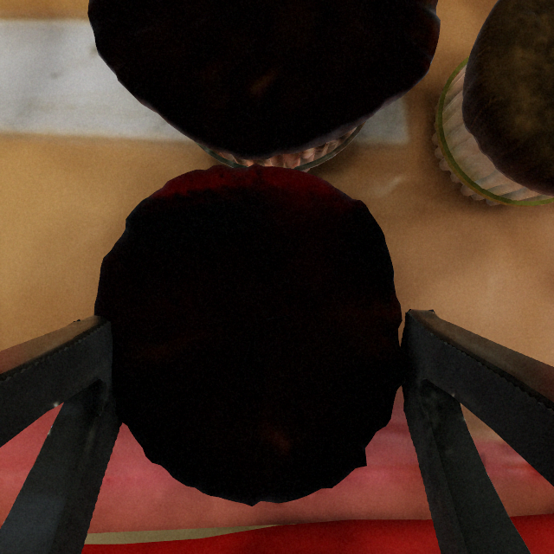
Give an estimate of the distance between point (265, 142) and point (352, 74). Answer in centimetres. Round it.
2 cm
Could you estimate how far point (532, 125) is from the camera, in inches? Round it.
3 in
